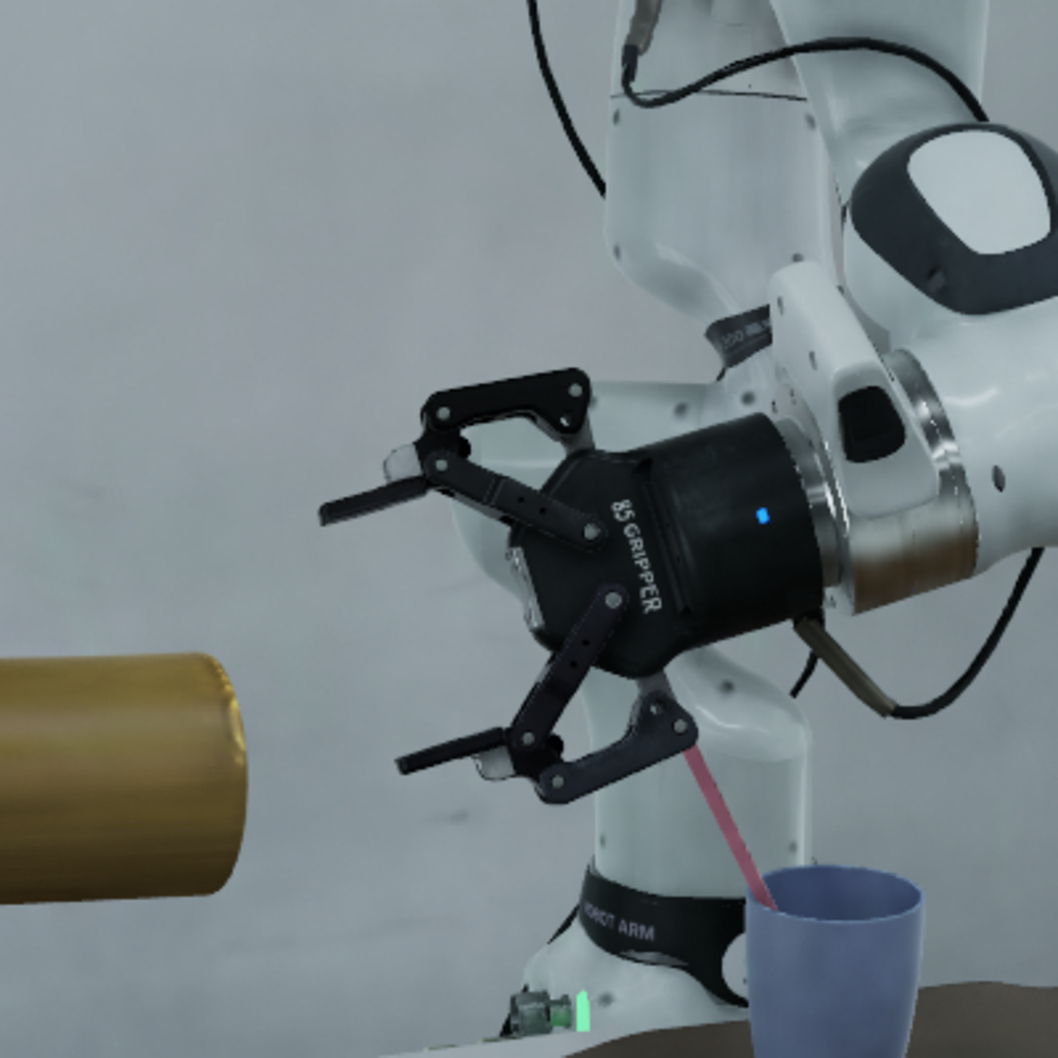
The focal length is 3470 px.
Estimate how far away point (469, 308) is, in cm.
215.3
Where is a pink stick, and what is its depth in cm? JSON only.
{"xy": [736, 839], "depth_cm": 148.0}
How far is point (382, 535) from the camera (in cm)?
216.3
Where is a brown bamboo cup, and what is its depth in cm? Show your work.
Position in the image: (43, 818)
Opposite edges: (79, 656), (86, 901)
Apparent span = sqrt((86 - 79)**2 + (901 - 656)**2) = 245 px
True span ~ 7.9 cm
Distance from the camera = focal length * true span / apparent span = 3470 * 7.9 / 245 = 111.9 cm
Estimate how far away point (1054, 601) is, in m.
2.341
